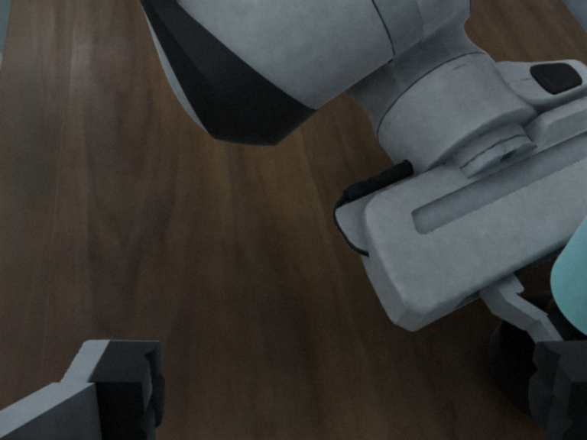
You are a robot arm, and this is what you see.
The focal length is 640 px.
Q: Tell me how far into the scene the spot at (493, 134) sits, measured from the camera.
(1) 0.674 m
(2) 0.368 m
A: (2) 0.368 m
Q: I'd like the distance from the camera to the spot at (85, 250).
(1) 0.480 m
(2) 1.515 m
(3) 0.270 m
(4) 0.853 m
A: (1) 0.480 m
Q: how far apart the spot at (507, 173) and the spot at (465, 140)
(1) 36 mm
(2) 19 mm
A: (1) 36 mm
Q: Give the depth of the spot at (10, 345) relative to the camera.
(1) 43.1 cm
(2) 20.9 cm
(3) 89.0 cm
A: (1) 43.1 cm
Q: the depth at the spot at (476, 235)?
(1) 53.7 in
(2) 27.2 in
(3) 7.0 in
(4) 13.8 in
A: (4) 13.8 in
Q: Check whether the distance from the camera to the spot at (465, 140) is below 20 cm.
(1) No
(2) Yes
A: (1) No
